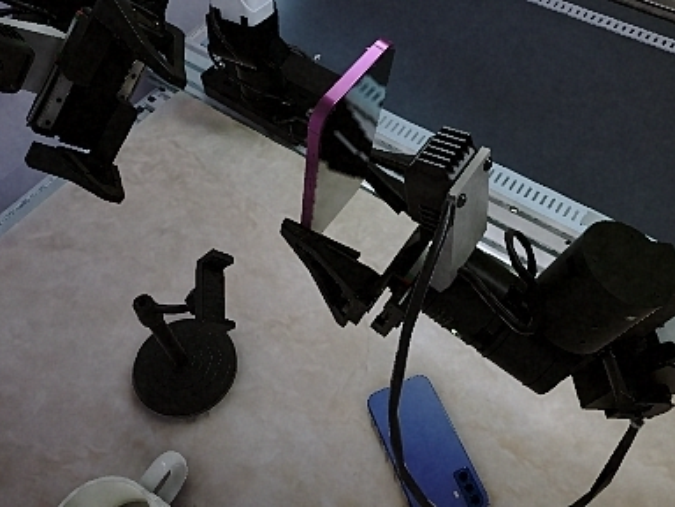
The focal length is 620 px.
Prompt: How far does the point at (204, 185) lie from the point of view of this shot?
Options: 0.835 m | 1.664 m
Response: 0.835 m

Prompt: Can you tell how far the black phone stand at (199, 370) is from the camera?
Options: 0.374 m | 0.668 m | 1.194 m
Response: 0.668 m

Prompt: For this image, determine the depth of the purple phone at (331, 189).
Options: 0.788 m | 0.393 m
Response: 0.393 m

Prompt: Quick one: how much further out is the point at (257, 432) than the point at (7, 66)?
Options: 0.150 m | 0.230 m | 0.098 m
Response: 0.230 m

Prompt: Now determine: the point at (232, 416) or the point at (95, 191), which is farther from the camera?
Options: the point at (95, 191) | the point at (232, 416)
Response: the point at (232, 416)

